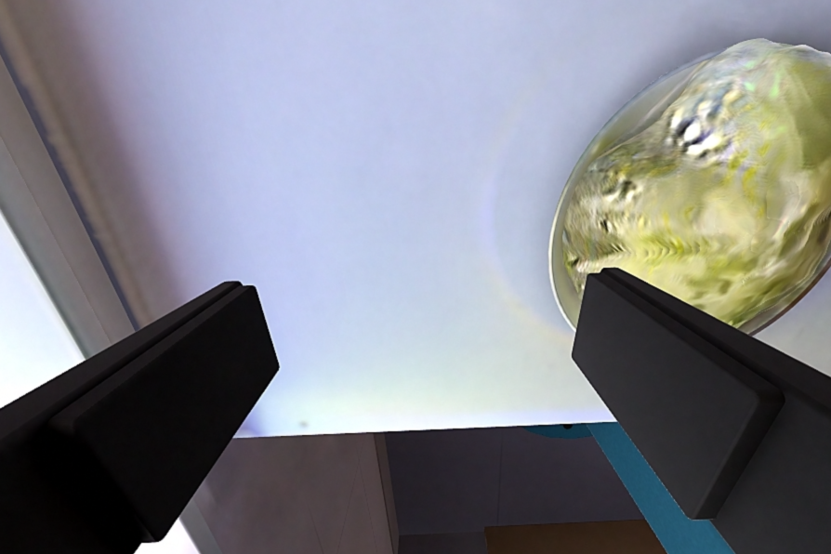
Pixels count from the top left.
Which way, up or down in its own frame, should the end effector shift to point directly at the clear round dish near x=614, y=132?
up

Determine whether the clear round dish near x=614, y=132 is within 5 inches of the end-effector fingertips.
no

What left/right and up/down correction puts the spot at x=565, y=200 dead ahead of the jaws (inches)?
right by 3.3 inches, up by 0.4 inches

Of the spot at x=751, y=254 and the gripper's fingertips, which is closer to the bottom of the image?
the gripper's fingertips

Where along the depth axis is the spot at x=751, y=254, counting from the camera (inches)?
6.6 inches

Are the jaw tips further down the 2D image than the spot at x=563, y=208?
yes

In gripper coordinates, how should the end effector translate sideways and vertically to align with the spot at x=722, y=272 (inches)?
right by 6.4 inches, down by 0.9 inches

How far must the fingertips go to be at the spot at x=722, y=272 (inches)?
7.5 inches

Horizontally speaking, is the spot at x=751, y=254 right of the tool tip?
yes

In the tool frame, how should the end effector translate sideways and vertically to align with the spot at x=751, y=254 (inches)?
right by 6.7 inches, down by 0.4 inches

